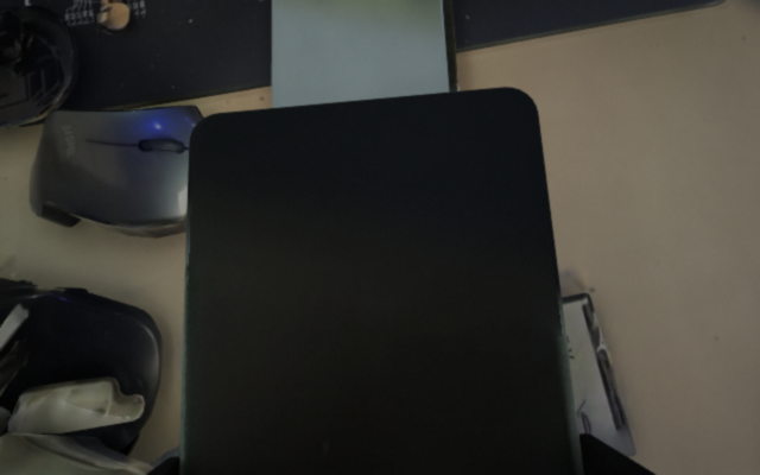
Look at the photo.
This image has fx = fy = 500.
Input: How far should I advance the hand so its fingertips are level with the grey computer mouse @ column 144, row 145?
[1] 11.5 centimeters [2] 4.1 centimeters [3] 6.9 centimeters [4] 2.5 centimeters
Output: [1]
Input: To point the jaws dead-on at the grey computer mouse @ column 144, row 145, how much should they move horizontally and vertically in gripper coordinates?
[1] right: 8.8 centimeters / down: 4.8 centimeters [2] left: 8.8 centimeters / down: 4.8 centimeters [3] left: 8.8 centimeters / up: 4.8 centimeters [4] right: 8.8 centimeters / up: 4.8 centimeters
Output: [3]
